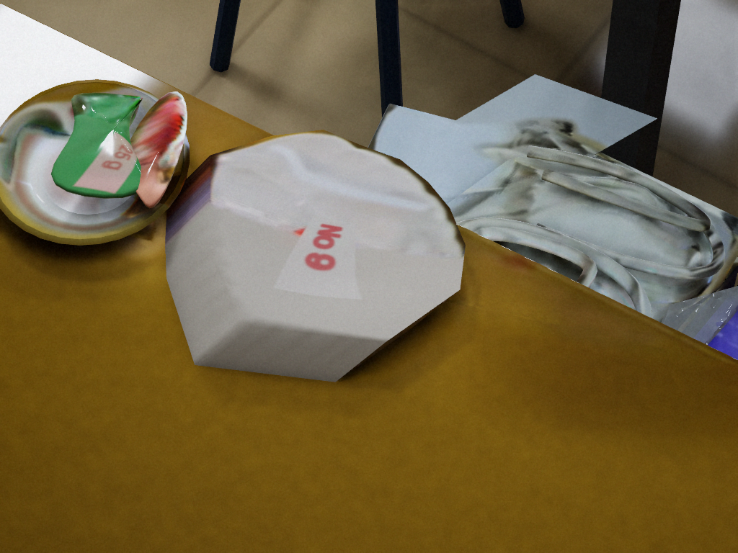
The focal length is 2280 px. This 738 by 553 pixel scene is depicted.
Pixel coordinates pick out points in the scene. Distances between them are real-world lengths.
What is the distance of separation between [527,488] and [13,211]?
1.460ft

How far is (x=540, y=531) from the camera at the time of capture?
5.270ft

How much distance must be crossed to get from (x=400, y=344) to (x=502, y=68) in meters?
1.227

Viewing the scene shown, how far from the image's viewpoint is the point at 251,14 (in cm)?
291.9

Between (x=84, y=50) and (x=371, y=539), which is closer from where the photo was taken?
(x=371, y=539)

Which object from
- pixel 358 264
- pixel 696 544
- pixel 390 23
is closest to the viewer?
pixel 696 544

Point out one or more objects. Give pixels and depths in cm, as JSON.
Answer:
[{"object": "white food packaging", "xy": [388, 248], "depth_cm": 171.1}, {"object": "green packet", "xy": [103, 140], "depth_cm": 174.0}, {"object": "red packet", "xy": [156, 158], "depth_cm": 173.1}]

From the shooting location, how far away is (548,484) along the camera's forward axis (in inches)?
64.02

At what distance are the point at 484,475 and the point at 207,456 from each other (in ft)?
0.654

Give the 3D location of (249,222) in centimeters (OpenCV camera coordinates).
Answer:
(-9.1, -4.1, 172.1)

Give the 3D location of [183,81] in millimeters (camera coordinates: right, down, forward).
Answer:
(-233, -245, 2863)

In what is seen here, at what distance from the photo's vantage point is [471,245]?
173.5 cm

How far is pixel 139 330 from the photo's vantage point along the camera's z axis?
1699 mm

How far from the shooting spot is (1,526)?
1.614 m

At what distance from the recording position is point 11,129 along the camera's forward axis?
177.4 centimetres

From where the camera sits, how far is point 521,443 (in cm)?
164.4

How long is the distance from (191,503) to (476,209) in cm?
65.3

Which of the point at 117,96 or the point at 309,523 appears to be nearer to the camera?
the point at 309,523
